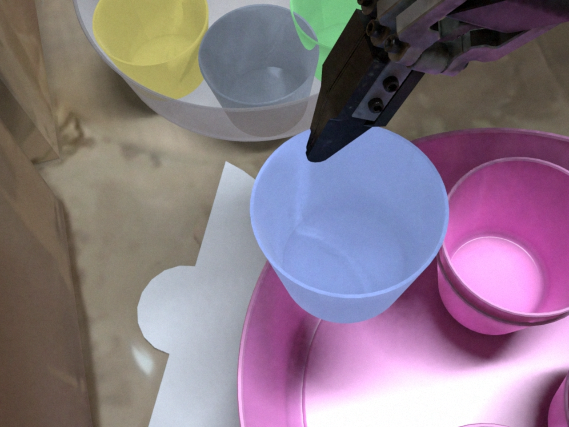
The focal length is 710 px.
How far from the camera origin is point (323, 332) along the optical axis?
40.2cm

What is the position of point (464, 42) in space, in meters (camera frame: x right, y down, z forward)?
(0.053, -0.051, 0.210)

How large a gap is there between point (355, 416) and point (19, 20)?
1.051 feet

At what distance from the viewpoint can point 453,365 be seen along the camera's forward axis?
0.391m

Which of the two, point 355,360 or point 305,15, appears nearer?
point 355,360

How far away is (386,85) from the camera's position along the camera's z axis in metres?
0.230

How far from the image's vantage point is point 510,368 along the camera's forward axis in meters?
0.388

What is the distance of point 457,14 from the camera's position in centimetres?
19.0

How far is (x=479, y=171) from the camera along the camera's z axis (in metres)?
0.345

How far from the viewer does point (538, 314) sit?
31.1 cm

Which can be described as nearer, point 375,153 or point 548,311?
point 375,153

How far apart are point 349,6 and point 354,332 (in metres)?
0.216

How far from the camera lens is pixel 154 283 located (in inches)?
16.56

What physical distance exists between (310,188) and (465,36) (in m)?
0.105

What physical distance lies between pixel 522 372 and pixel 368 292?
143 mm

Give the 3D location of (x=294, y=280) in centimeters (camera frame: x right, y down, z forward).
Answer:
(0.3, 2.3, 24.2)
